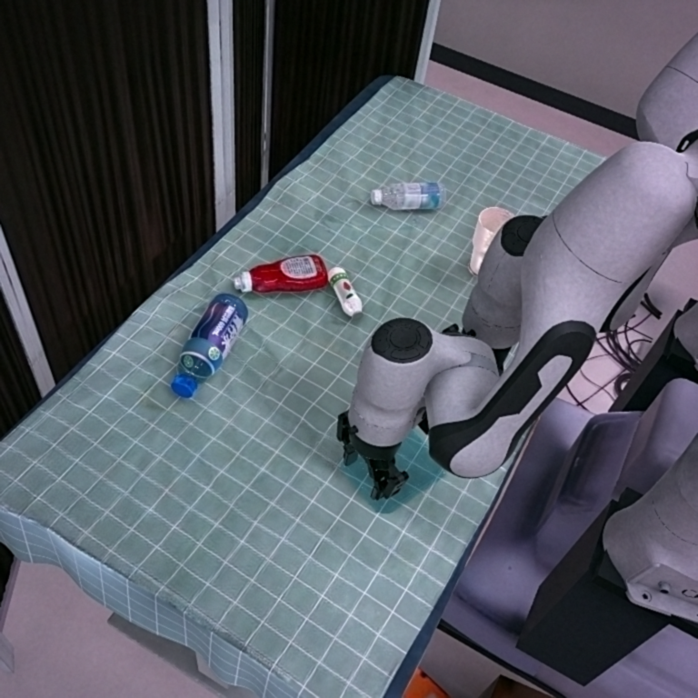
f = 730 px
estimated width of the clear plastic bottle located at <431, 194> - 0.2 feet
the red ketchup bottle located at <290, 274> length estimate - 0.5 feet
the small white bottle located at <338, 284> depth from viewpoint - 4.5 feet
